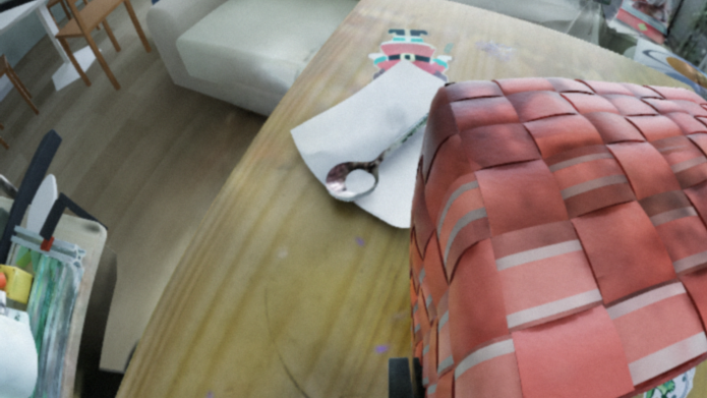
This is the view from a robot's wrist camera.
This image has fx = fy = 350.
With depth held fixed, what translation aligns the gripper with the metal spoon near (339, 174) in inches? 1.8 inches to the left and 2.9 inches up
